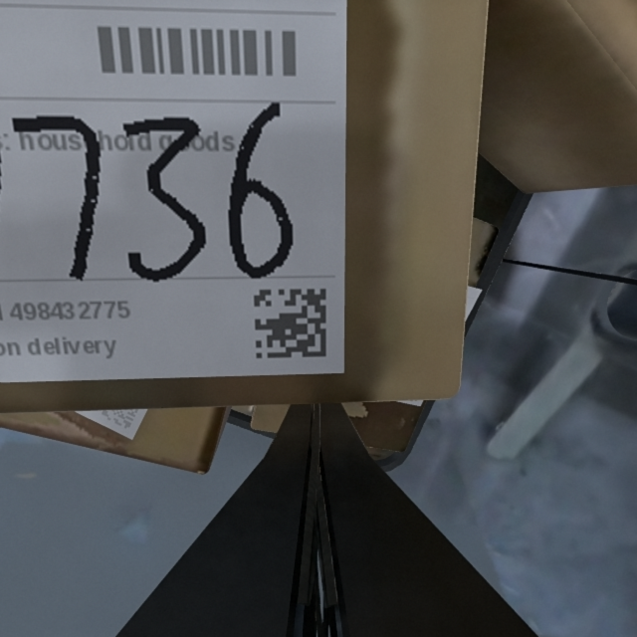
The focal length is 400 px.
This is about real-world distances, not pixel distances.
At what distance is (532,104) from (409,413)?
170 mm

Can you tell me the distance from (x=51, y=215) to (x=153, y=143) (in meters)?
0.020

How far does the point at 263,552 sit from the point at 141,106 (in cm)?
6.4

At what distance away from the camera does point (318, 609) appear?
0.073 metres

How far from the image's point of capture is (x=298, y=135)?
0.063m

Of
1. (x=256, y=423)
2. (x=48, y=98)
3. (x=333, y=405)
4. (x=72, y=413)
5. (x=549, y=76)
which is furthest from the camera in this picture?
(x=256, y=423)

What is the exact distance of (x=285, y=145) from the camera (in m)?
0.063

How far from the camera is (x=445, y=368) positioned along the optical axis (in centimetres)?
7.3

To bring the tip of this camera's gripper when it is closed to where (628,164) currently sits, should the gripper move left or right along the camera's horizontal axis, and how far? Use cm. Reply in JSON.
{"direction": "right", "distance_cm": 11.7}

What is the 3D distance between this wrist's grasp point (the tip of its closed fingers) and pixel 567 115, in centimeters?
14.2

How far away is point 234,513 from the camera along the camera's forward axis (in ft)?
0.169

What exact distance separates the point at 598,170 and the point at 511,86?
0.165 ft

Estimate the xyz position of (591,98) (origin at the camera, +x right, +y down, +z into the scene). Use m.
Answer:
(0.091, -0.074, 0.133)

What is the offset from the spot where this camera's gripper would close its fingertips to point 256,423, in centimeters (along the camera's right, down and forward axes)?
(-3.6, 4.2, 14.0)

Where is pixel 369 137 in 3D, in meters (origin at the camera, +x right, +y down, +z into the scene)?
(0.008, -0.029, 0.064)

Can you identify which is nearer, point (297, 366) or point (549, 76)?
point (297, 366)

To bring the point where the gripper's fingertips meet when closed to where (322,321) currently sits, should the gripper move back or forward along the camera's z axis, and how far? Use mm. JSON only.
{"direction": "back", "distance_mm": 29}

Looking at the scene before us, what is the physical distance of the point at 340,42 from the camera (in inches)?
2.38

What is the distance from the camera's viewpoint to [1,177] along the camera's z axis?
62mm

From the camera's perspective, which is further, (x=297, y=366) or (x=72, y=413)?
(x=72, y=413)

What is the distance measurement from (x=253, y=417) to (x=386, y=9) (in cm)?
21.4

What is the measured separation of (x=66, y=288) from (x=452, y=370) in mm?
68

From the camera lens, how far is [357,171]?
65mm

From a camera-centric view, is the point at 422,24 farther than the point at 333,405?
No

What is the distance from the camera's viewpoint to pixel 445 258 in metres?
0.069

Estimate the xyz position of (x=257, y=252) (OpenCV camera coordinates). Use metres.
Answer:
(-0.010, -0.011, 0.066)

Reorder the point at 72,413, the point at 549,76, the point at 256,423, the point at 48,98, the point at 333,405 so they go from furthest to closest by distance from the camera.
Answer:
the point at 256,423 > the point at 72,413 > the point at 549,76 > the point at 333,405 > the point at 48,98
